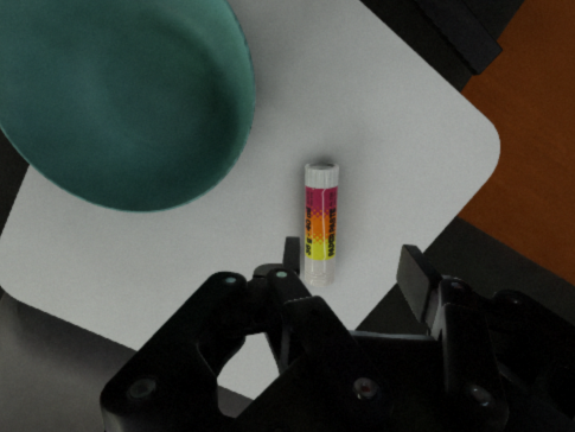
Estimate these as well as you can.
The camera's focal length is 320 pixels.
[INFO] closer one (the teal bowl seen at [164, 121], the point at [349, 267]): The teal bowl seen at [164, 121]
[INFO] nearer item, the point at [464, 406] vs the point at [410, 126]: The point at [464, 406]
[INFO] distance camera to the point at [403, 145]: 284 millimeters
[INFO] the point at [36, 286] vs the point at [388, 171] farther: The point at [36, 286]
